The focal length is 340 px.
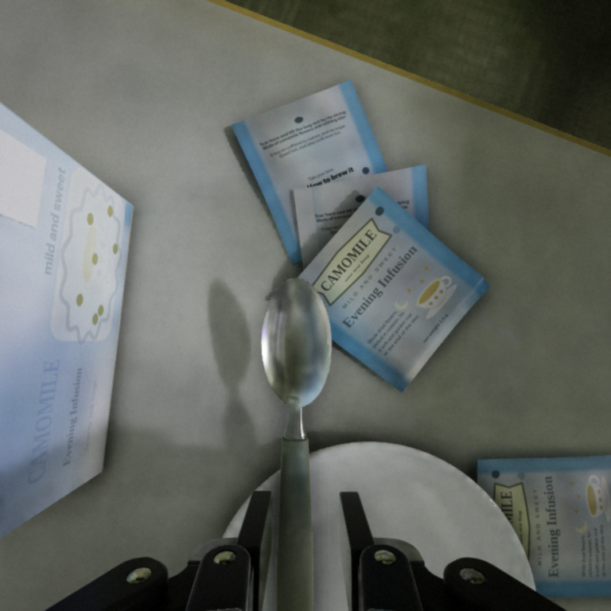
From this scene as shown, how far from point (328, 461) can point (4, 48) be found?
265 mm

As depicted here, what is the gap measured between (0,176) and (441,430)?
7.58 inches

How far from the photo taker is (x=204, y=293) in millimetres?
168

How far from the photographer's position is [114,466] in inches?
6.32

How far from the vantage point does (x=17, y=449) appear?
109 mm

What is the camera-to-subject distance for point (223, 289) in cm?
16.9

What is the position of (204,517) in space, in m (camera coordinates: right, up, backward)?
(-0.047, -0.099, -0.159)

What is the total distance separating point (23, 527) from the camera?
15.7 centimetres

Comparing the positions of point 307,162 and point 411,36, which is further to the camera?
point 411,36

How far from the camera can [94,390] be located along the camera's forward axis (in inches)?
5.83

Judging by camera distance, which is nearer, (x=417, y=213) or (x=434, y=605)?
(x=434, y=605)

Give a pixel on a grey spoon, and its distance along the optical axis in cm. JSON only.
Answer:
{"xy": [289, 362], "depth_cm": 14.7}

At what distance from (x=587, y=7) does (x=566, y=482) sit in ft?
3.246

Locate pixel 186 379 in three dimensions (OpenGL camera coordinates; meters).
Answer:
(-0.058, -0.036, -0.165)

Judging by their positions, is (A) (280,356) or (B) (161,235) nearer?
(A) (280,356)

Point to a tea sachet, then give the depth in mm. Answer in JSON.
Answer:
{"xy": [286, 145], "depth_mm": 171}

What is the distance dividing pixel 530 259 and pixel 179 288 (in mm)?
178

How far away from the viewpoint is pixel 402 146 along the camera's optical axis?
17.7 centimetres

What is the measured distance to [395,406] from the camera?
165 mm
